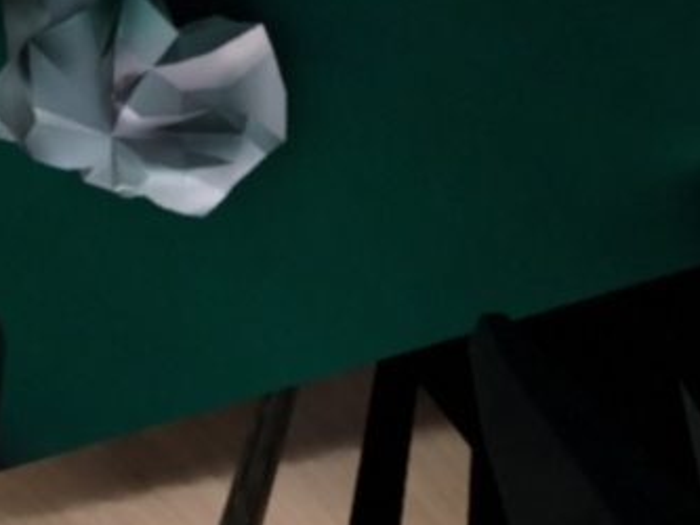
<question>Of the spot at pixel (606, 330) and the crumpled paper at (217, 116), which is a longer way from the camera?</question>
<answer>The spot at pixel (606, 330).</answer>
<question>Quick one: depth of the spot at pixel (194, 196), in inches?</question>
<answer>About 8.4 inches.</answer>
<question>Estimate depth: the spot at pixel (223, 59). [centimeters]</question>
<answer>About 19.3 centimeters.</answer>
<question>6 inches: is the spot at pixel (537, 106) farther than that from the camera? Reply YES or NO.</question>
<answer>YES.</answer>
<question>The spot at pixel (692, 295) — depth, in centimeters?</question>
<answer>About 98.7 centimeters.</answer>
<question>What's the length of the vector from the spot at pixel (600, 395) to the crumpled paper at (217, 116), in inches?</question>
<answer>About 39.0 inches.</answer>
